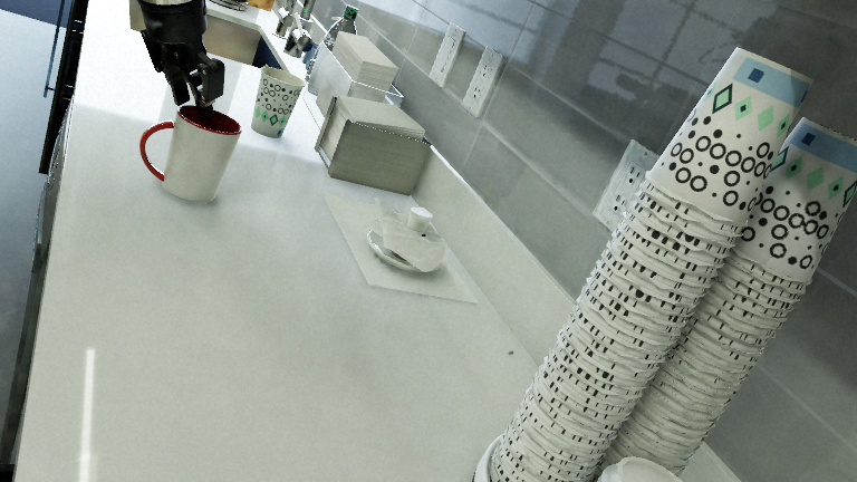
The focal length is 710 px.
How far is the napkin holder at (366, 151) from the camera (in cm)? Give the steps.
True span ≈ 20.8 cm
Opposite edges: (320, 131), (418, 174)
Apparent span = sqrt((418 - 320)^2 + (174 - 131)^2) = 107 px
Depth = focal length * true span / apparent span = 710 * 20.8 / 107 = 138.0 cm
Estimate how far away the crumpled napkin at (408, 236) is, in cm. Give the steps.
True span ≈ 10.8 cm
Opposite edges: (380, 218), (442, 258)
Apparent span = sqrt((442 - 380)^2 + (258 - 218)^2) = 74 px
Depth = focal length * true span / apparent span = 710 * 10.8 / 74 = 103.6 cm
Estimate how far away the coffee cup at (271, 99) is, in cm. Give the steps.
True span ≈ 13.4 cm
Opposite edges: (256, 132), (285, 71)
Apparent span = sqrt((285 - 256)^2 + (132 - 71)^2) = 68 px
Depth = focal length * true span / apparent span = 710 * 13.4 / 68 = 139.9 cm
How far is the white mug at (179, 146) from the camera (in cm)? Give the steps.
True span ≈ 11.5 cm
Opposite edges: (144, 132), (227, 167)
Apparent span = sqrt((227 - 144)^2 + (167 - 132)^2) = 90 px
Depth = focal length * true span / apparent span = 710 * 11.5 / 90 = 90.7 cm
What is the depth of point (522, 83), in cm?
113.1
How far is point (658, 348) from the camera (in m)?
0.589
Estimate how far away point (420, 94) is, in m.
1.447
